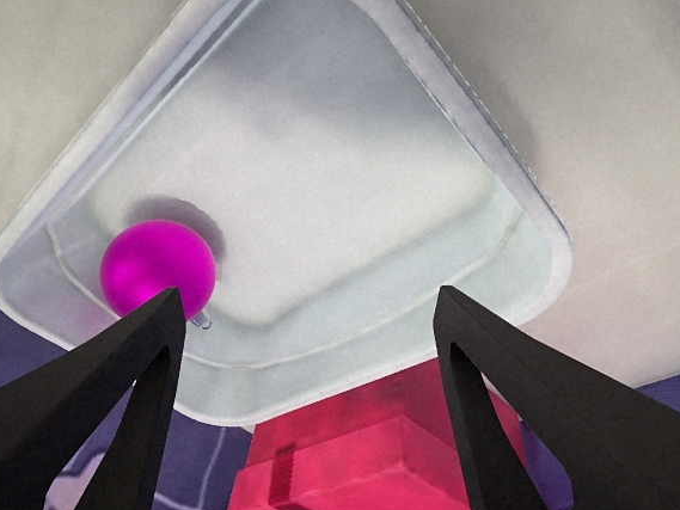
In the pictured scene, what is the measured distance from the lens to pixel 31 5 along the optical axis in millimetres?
188

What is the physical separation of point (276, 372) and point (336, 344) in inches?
1.90

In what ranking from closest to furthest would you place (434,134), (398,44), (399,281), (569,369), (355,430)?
(569,369)
(398,44)
(434,134)
(399,281)
(355,430)

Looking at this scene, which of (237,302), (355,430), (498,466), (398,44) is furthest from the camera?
(237,302)

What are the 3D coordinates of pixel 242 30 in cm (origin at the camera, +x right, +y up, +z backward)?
(-4.0, 9.1, -18.4)

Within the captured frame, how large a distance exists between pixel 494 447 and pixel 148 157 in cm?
20.5

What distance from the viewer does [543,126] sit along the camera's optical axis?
20.2cm

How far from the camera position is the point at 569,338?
11.52 inches

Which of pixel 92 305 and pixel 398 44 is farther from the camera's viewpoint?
pixel 92 305

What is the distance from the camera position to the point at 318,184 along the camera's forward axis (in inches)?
9.09

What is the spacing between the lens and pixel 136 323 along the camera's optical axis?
0.090 metres

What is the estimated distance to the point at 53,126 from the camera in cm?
22.6

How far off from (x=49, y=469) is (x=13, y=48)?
215mm

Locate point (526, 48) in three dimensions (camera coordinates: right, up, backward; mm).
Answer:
(73, 81, -182)

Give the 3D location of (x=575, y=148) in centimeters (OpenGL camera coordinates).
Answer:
(10.5, 4.8, -20.8)

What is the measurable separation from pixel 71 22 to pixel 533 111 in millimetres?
201

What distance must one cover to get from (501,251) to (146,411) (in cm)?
15.8

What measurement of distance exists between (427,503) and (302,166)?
194 mm

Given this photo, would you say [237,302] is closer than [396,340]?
No

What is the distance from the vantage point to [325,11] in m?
0.177

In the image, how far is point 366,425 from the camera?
270 millimetres

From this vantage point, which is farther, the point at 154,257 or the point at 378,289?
the point at 378,289

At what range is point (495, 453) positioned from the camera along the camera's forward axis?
0.100 meters
